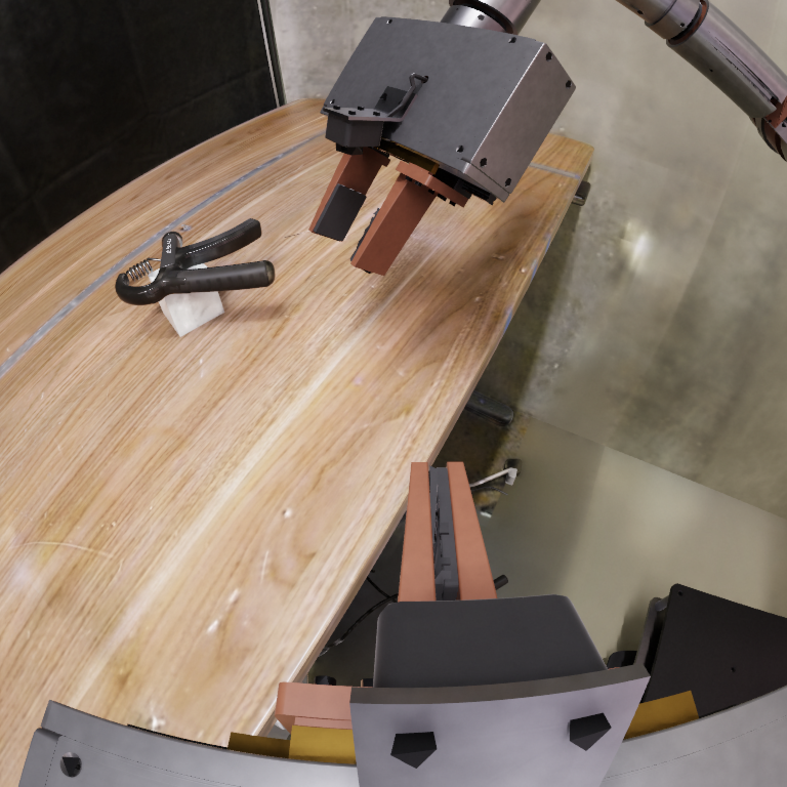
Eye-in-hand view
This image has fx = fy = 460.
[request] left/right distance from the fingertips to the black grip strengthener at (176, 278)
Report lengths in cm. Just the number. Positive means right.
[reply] -20.6
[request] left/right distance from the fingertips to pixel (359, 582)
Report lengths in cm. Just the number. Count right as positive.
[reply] -3.7
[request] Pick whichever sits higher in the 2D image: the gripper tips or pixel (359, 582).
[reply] the gripper tips
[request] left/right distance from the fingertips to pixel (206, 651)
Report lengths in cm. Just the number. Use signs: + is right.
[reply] -12.9
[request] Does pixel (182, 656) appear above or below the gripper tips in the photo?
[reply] below
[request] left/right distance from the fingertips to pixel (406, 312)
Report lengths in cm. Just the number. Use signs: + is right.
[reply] -0.5
